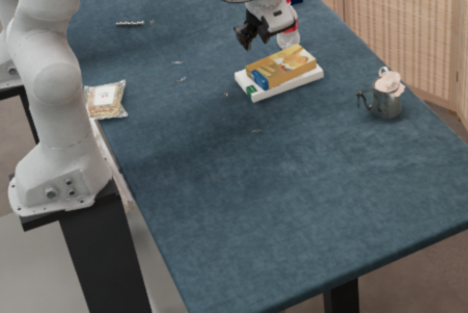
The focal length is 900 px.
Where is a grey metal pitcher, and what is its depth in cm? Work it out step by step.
Pixel: (380, 104)
Endpoints: (362, 89), (401, 106)
Span in the image = √((401 − 362)² + (106 − 89)²) = 43 px
Real span ≈ 10.6 cm
Depth = focal length × real span / span in the image = 900 × 10.6 / 43 = 221.9 cm
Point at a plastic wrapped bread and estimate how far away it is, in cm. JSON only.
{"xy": [101, 99], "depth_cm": 219.4}
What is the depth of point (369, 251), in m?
1.799
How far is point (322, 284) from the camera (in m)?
1.743
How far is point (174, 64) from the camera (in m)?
2.348
